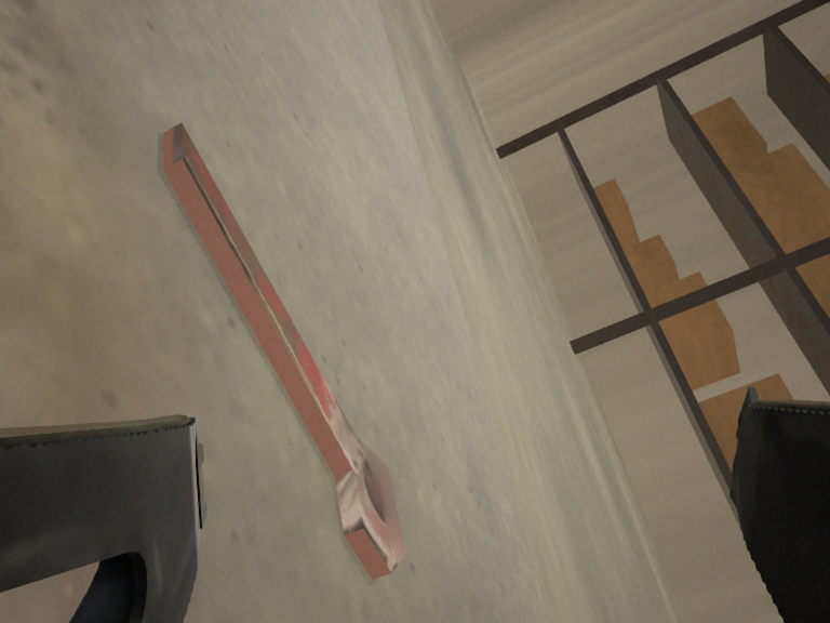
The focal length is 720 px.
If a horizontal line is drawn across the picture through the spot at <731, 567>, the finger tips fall above it.
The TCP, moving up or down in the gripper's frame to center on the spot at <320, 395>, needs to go 109 millimetres down.
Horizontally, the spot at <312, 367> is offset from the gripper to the left.
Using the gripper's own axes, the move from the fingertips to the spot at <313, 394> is 61 millimetres left, 105 millimetres down and 288 millimetres forward.
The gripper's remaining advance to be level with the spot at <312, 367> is 305 millimetres.
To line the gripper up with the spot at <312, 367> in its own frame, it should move 64 millimetres left and 96 millimetres down.
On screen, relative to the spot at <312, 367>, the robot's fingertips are lower.
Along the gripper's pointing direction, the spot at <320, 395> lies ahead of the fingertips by 295 millimetres.
